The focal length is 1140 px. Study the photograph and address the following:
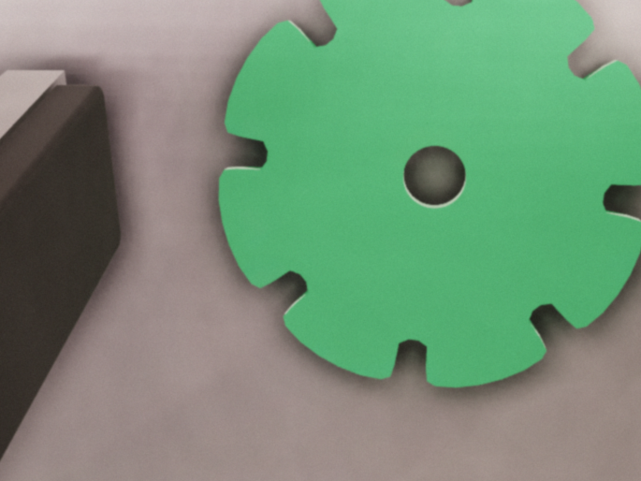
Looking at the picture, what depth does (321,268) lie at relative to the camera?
0.089 meters

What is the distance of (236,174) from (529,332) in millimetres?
26

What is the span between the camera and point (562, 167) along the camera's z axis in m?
0.086

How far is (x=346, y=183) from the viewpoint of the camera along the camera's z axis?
0.088 meters

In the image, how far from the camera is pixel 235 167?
0.293ft

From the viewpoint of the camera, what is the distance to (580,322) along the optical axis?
0.088m

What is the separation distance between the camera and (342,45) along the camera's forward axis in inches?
3.39

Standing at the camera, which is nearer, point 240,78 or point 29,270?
point 29,270

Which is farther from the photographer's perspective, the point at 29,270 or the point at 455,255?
the point at 455,255

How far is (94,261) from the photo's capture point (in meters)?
0.078

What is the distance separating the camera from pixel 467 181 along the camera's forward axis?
3.42 inches

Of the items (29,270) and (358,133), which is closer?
(29,270)

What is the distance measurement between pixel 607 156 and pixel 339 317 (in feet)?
0.079

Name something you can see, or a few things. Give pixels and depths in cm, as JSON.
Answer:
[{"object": "green snowflake block", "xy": [555, 165], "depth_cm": 8.6}]

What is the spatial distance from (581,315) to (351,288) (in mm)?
18

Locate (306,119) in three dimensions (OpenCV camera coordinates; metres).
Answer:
(-0.001, -0.009, 0.087)

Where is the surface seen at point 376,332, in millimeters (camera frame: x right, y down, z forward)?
(4, 7, 90)
